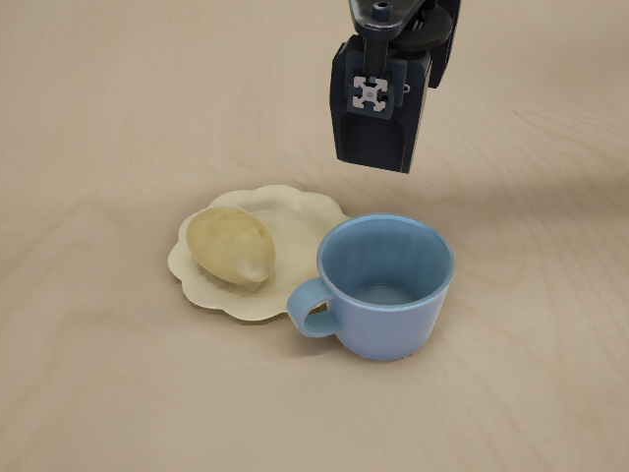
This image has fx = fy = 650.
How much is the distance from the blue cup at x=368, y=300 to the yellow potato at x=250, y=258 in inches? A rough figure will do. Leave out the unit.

2

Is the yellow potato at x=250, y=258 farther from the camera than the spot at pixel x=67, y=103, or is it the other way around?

spot at pixel x=67, y=103

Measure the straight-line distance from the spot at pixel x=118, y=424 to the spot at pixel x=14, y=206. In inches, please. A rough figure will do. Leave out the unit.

7

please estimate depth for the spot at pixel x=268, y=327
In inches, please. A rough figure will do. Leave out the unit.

12

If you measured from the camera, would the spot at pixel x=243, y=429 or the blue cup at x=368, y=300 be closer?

spot at pixel x=243, y=429

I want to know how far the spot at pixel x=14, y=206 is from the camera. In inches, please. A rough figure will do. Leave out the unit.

14

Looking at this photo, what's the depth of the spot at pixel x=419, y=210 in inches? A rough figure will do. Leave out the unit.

14

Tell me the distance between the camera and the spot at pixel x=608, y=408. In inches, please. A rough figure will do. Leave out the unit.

10

